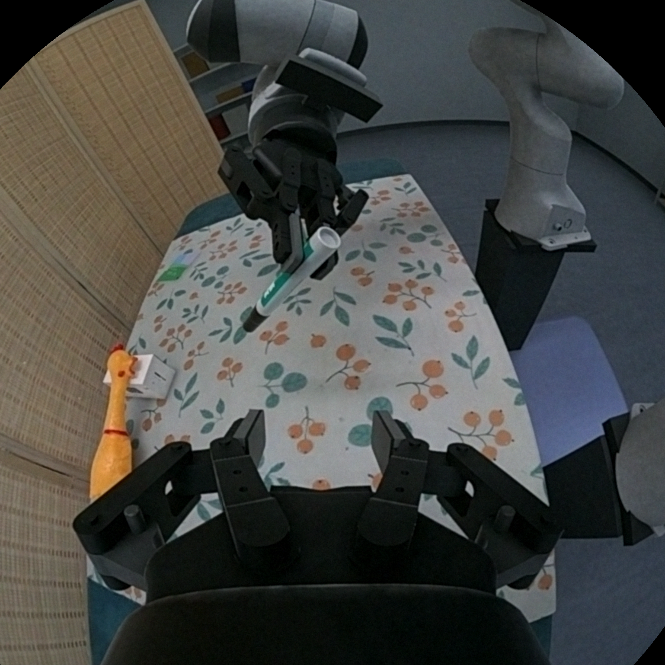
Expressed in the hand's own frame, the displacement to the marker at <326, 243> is zero centimetres right, ten centimetres up and three centimetres forward.
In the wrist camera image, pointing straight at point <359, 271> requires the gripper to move up.
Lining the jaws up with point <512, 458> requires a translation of twenty-three centimetres right and ten centimetres down.
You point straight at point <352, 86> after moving three centimetres right and twenty-five centimetres up.
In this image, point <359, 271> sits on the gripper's right.
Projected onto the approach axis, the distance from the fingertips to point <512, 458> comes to eleven centimetres.
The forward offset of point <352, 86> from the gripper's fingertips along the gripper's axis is seven centimetres.
